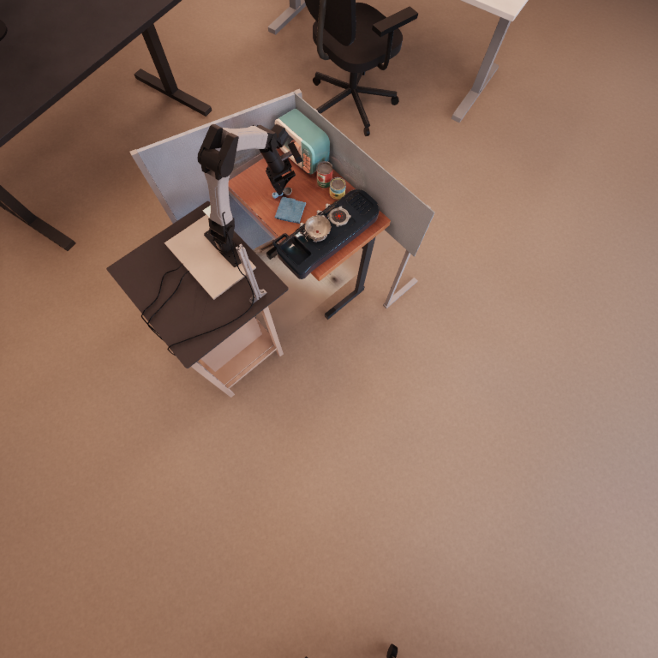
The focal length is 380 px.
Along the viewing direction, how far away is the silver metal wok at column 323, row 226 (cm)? 148 cm
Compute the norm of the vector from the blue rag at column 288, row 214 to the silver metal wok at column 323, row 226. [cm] 17 cm
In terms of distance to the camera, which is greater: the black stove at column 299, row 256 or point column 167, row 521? point column 167, row 521
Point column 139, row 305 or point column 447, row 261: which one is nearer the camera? point column 139, row 305
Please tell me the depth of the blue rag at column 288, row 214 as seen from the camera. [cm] 155 cm
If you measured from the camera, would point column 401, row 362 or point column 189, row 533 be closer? point column 189, row 533
